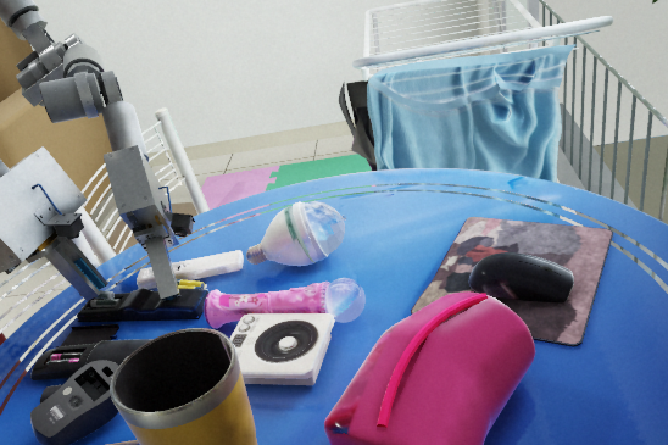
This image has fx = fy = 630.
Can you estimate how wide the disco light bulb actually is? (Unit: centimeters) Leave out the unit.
10.2
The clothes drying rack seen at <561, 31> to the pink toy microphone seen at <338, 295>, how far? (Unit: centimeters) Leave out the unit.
68.6
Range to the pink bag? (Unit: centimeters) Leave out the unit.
49.7
